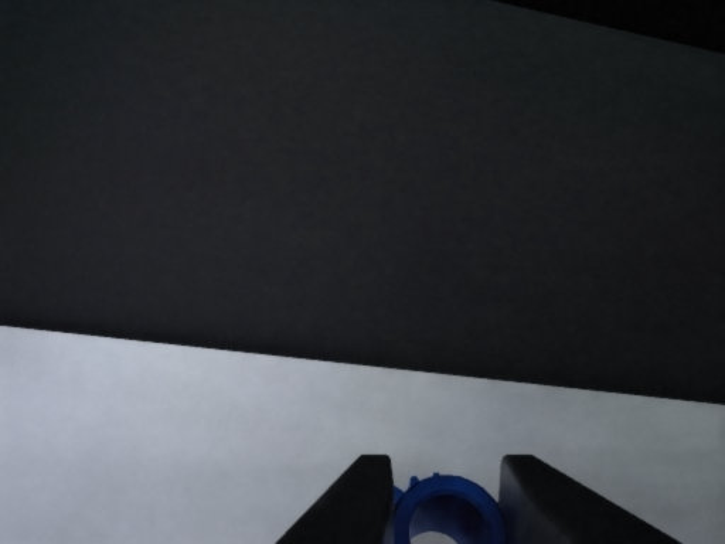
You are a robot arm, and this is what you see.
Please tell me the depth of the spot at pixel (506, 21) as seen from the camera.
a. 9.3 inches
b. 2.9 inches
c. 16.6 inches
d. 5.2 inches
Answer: a
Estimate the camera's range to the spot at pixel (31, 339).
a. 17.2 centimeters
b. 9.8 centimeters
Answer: a
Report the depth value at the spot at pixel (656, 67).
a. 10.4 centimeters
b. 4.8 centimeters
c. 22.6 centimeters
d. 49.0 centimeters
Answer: c
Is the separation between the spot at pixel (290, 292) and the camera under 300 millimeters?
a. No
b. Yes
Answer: b
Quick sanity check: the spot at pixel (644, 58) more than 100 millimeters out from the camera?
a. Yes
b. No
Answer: a
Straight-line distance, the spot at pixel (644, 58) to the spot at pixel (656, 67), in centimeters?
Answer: 0.4 centimeters
